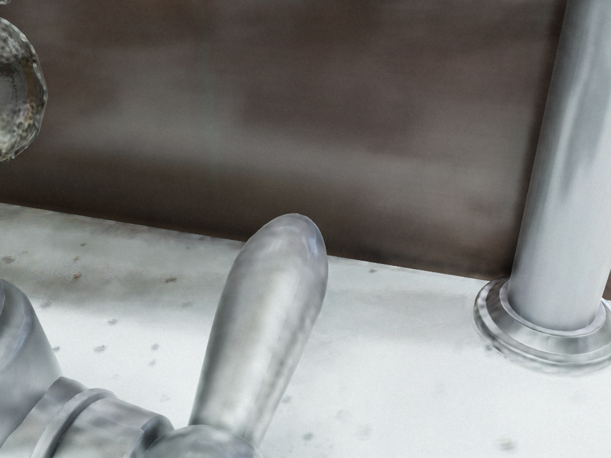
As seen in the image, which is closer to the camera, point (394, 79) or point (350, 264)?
point (394, 79)

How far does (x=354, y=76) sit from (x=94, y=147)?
0.108m

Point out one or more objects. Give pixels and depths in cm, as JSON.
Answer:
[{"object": "tap lever", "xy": [289, 310], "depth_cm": 11.3}]

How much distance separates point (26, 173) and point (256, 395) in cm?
18.8

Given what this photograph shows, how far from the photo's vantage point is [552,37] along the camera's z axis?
0.166 m

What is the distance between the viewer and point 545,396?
167mm

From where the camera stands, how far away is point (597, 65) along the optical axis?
13.8 centimetres

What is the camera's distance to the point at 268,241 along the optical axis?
12.3 centimetres

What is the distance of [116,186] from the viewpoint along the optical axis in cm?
23.9

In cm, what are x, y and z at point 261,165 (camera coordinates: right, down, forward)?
(-1.6, -2.3, 21.5)

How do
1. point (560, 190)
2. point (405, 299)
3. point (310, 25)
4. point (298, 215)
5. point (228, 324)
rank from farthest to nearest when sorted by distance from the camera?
point (405, 299), point (310, 25), point (560, 190), point (298, 215), point (228, 324)

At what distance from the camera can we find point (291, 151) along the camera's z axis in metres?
0.208

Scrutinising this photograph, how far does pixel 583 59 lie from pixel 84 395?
0.422ft

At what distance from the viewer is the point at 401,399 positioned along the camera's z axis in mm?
167

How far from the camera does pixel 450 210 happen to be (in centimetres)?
20.2

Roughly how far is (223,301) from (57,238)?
14.7 cm

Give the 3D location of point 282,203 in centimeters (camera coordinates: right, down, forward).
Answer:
(-0.8, -0.9, 22.1)

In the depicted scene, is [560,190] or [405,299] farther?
[405,299]
